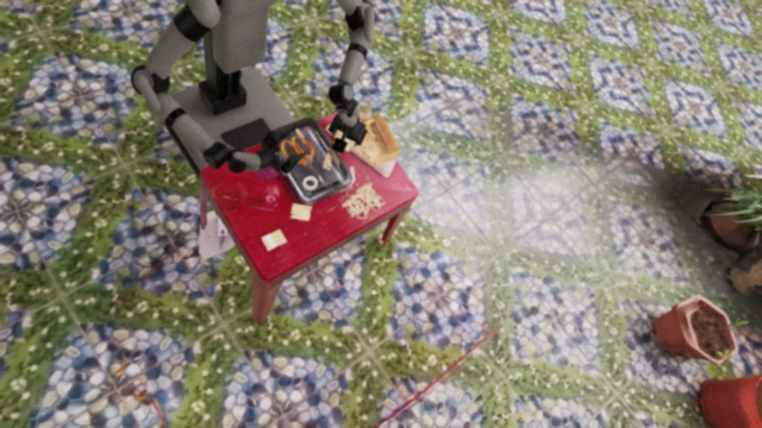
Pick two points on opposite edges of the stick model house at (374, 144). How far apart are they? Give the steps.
Real size ≈ 15.7 cm
Endpoints: (363, 160), (388, 127)
Apparent size = √((388 - 363)² + (160 - 127)²) = 41 px
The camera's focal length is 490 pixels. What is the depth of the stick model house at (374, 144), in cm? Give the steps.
Distance = focal length × real size / apparent size = 490 × 15.7 / 41 = 187.6 cm
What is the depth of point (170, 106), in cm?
142.0
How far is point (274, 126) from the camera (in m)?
2.129
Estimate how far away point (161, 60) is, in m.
1.369
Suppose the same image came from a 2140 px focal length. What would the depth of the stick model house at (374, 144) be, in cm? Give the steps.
Distance = focal length × real size / apparent size = 2140 × 15.7 / 41 = 819.5 cm
